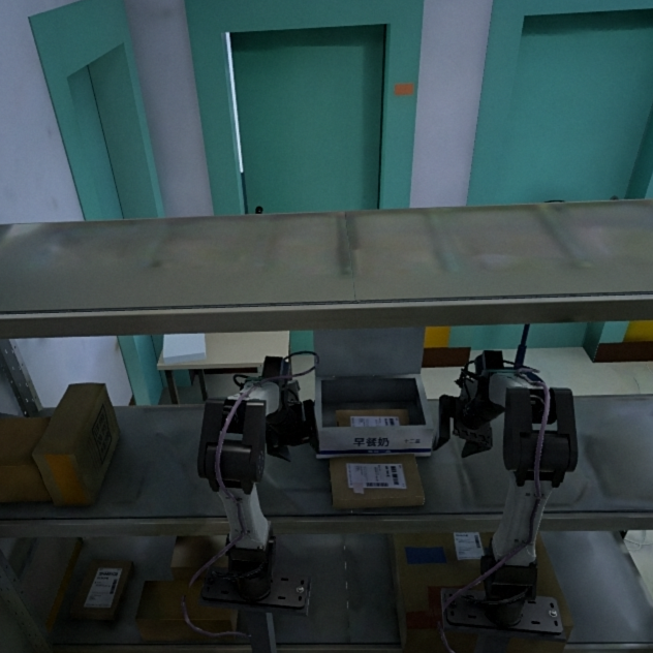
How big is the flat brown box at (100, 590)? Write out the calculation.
Real size ≈ 18.2 cm
Endpoints: (91, 618), (112, 560)
Size in the image = √((112 - 91)² + (618 - 560)²) = 62 px
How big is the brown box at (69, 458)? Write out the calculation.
Real size ≈ 29.5 cm
Endpoints: (53, 504), (98, 383)
Size in the image = √((98 - 53)² + (504 - 383)²) = 129 px
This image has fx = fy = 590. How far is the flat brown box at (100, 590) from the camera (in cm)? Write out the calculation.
Depth = focal length × real size / size in the image = 590 × 18.2 / 62 = 173.2 cm
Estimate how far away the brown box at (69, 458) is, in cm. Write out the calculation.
Depth = focal length × real size / size in the image = 590 × 29.5 / 129 = 134.9 cm
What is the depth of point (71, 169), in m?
2.006
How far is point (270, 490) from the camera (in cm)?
135.1
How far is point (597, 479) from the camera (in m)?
1.326
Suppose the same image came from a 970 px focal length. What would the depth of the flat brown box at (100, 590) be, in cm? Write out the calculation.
Depth = focal length × real size / size in the image = 970 × 18.2 / 62 = 284.7 cm
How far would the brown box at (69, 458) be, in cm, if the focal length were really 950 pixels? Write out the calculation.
Depth = focal length × real size / size in the image = 950 × 29.5 / 129 = 217.2 cm
